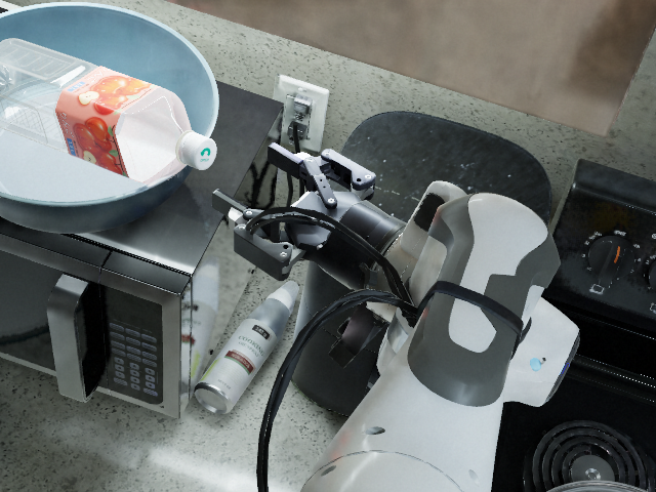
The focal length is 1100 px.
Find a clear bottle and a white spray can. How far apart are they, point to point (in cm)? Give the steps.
Clear bottle: pixel (120, 123), depth ≈ 103.1 cm
White spray can: pixel (252, 347), depth ≈ 138.4 cm
Gap across the image ≈ 25.5 cm
Depth gap = 138.4 - 103.1 = 35.3 cm
Straight-line distance = √(gap across the image² + depth gap²) = √(25.5² + 35.3²) = 43.5 cm
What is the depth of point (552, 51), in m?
0.885
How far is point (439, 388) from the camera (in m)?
0.640
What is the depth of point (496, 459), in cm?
133.2
